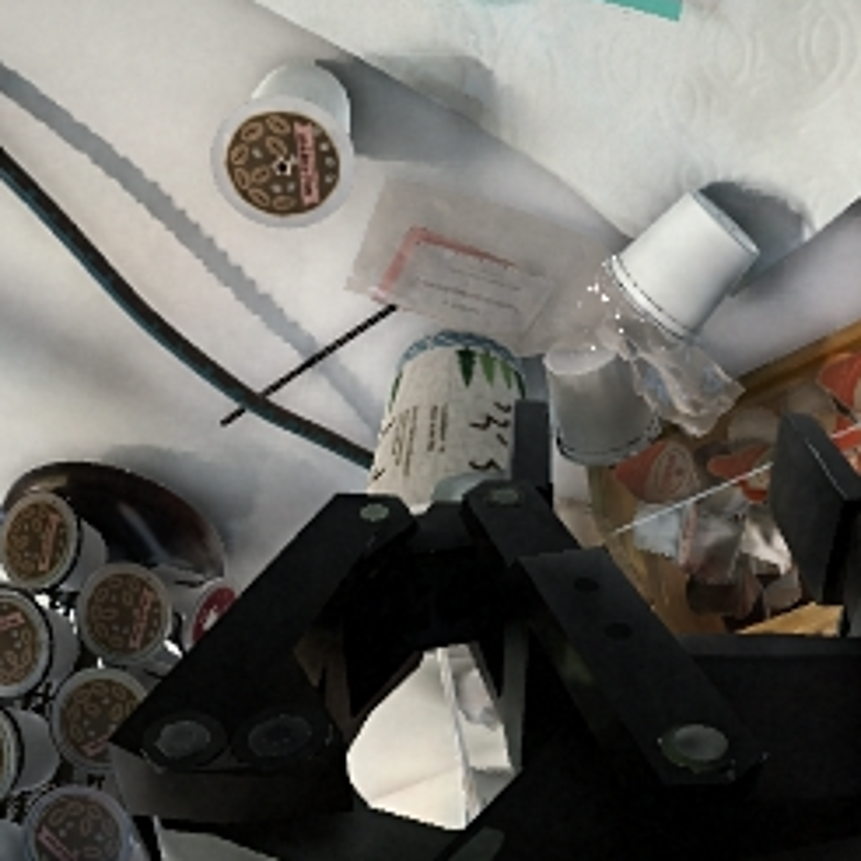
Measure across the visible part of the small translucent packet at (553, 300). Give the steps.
Actual size: about 16.2 cm
Opposite edges: (367, 221), (723, 372)
Apparent size = sqrt((723 - 367)^2 + (372 - 221)^2) = 387 px
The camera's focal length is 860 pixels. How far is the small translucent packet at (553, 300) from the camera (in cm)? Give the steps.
Depth = focal length * actual size / apparent size = 860 * 16.2 / 387 = 36.0 cm
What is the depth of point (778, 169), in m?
0.32
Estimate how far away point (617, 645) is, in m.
0.09
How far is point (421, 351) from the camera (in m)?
0.37
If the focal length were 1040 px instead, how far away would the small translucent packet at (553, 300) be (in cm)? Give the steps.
Depth = focal length * actual size / apparent size = 1040 * 16.2 / 387 = 43.5 cm
